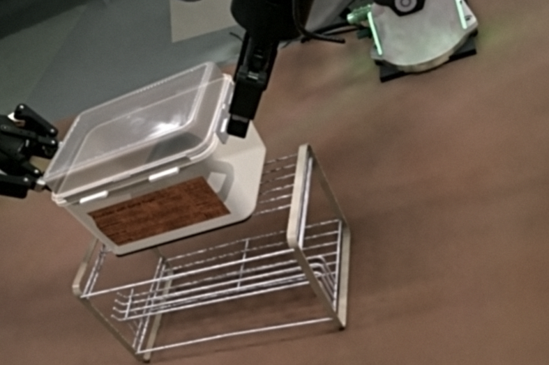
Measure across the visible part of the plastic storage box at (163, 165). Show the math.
True span: about 23.9 cm
Edges: (63, 206), (255, 129)
Span in pixels = sqrt((255 - 63)^2 + (206 - 129)^2) = 207 px
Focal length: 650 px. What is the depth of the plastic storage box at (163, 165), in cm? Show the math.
Distance = focal length * true span / span in pixels = 650 * 23.9 / 207 = 75.0 cm
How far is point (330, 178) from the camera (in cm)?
102.6
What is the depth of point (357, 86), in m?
1.173
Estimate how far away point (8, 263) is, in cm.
126.7
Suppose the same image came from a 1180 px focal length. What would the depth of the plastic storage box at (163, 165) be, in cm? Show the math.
Distance = focal length * true span / span in pixels = 1180 * 23.9 / 207 = 136.2 cm
